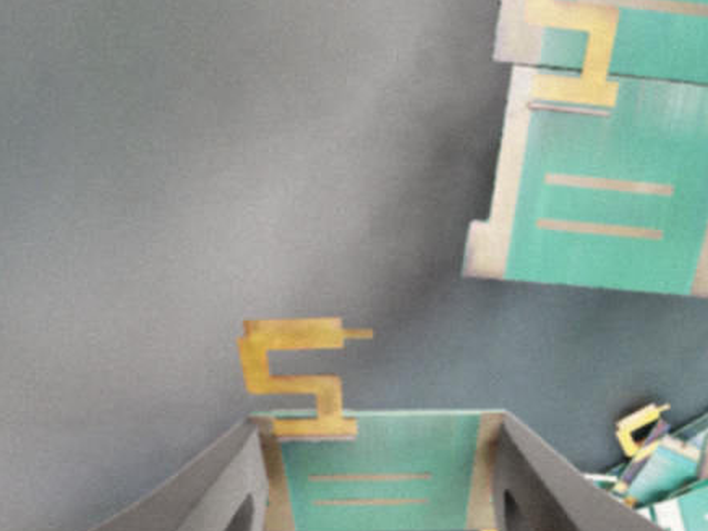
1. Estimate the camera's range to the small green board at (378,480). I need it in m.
It's roughly 0.112 meters from the lens.
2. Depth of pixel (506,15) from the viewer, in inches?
Close to 3.6 inches.
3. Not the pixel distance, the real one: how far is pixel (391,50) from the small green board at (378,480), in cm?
Around 11.9 centimeters.
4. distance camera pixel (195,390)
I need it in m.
Its depth is about 0.195 meters.
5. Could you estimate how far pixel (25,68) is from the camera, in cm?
Estimated at 16.8 centimeters.
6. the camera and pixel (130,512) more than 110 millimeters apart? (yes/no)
no
